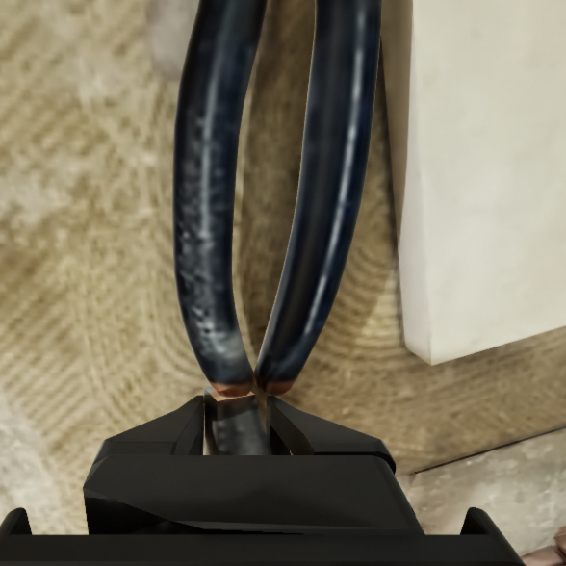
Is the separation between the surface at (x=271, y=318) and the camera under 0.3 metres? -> yes
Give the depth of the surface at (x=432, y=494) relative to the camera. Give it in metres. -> 0.244 metres
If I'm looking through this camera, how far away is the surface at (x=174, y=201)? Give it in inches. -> 5.3 inches
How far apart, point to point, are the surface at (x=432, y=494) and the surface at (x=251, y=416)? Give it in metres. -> 0.148 metres
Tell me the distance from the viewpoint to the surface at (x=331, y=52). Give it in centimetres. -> 13.4 centimetres
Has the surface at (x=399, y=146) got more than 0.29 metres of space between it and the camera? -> no
